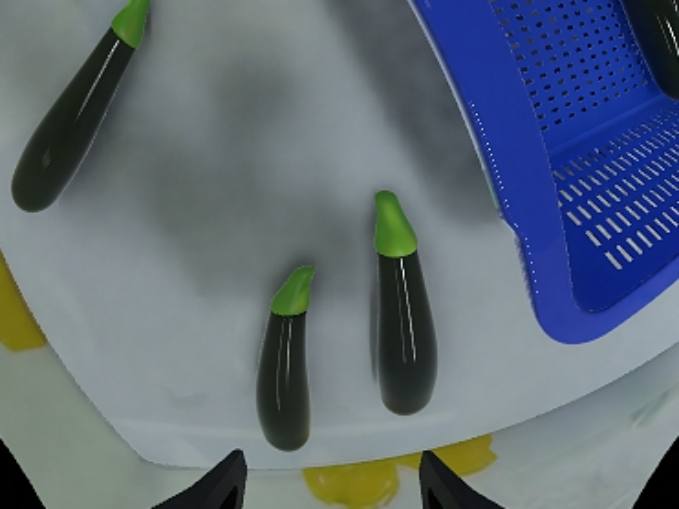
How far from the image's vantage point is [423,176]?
19.2cm

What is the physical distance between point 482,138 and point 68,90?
0.22 m

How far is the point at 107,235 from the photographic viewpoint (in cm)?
20.8

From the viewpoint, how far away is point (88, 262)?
21.8cm

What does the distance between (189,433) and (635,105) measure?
1.668 ft

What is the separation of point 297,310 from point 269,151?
98mm

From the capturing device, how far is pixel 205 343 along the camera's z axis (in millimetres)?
246

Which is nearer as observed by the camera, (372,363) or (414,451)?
(372,363)

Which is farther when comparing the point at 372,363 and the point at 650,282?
the point at 372,363

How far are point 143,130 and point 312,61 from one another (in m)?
0.12

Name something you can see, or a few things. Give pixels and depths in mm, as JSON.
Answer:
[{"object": "eggplant", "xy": [282, 420], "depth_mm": 223}, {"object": "blue plastic basket", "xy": [463, 41], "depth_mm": 67}]

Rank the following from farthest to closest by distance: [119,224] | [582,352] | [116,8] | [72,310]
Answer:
[582,352] > [72,310] > [119,224] > [116,8]

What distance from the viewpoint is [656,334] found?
0.26 meters

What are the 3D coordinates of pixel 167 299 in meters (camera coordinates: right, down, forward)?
(-0.130, 0.036, 0.230)

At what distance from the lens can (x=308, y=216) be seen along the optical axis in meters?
0.20

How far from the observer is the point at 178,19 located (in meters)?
0.15

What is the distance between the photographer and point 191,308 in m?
0.23

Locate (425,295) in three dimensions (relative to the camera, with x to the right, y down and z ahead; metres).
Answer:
(0.052, 0.025, 0.195)
